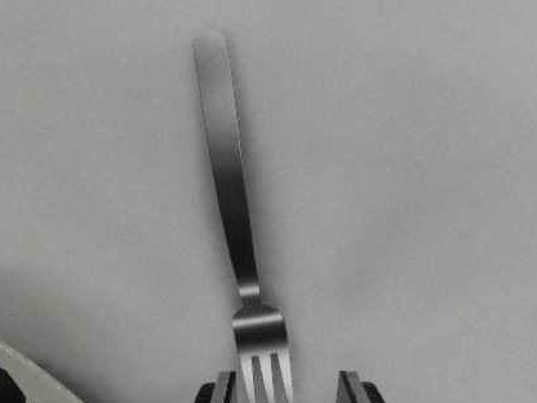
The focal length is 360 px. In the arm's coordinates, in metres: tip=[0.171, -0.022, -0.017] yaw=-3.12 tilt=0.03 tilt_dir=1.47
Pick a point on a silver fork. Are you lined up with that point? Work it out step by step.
Silver fork: at (220, 120)
Spot straight below the gripper: (286, 371)
Error right in the picture ≈ -0.030 m
Error up in the picture ≈ 0.115 m
Picture right, in the arm's axes = (cos(yaw), sin(yaw)) = (cos(-3.12), sin(-3.12)) = (-1.000, -0.022)
Picture up, in the arm's axes = (-sin(yaw), cos(yaw)) = (0.022, -1.000)
Move = error right × picture right + error up × picture up = -0.030 × (-1.000, -0.022) + 0.115 × (0.022, -1.000) = (0.033, -0.114) m
Target = tip + move = (0.171, -0.022) + (0.033, -0.114) = (0.204, -0.136) m
Length of the move = √(0.033² + (-0.114)²) = 0.119 m
Lined up (within 0.02 m)? 0.119 ≥ 0.02, so no
